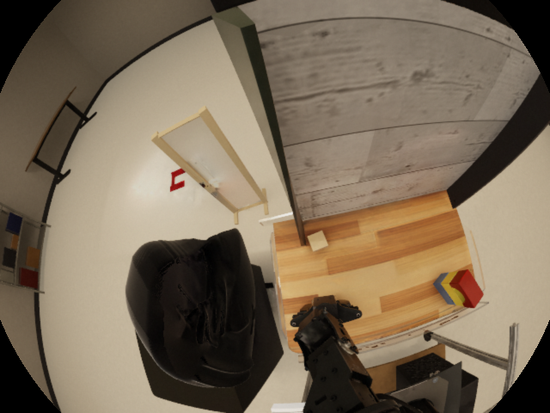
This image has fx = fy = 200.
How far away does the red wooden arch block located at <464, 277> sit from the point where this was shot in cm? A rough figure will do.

About 20 cm.

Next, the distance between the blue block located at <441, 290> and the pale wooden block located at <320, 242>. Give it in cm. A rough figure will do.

About 25 cm.

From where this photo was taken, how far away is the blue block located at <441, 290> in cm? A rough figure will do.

About 26 cm.

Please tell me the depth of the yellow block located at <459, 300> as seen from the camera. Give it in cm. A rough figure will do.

About 22 cm.

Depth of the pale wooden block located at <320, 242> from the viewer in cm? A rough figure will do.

About 35 cm.

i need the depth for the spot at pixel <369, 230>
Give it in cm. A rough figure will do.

About 35 cm.

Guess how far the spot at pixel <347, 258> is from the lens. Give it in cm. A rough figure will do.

About 34 cm.

